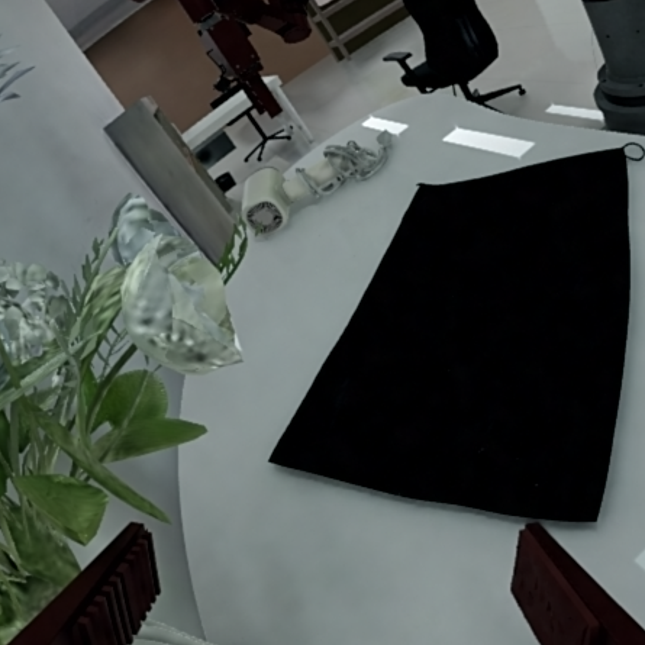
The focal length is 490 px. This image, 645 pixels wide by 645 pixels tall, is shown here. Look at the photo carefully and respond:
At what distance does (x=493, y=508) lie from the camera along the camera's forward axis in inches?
9.75

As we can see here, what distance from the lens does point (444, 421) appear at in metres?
0.31

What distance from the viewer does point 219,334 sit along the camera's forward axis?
132 millimetres

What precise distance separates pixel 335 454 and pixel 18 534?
8.88 inches

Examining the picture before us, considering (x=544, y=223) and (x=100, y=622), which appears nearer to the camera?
(x=100, y=622)

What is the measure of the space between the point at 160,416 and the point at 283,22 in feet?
2.88

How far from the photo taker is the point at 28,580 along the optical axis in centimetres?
15.7

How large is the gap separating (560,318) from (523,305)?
34mm

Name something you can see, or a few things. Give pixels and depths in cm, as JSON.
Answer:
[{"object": "cream hair dryer", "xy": [265, 183], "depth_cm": 70.0}, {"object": "black rectangular cloth", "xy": [505, 379], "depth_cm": 30.4}]

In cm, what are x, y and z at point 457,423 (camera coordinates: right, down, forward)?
(8.5, 6.7, 30.3)

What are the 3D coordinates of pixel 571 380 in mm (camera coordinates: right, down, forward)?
(149, 40, 272)

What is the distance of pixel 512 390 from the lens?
0.29 meters

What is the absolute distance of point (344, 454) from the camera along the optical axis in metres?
0.34

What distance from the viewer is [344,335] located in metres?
0.44

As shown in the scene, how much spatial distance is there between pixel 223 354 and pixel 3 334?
8.0 centimetres

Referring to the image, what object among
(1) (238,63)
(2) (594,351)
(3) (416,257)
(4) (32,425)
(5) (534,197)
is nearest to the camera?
(4) (32,425)

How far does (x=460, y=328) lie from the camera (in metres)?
0.36

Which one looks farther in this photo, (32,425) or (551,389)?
(551,389)
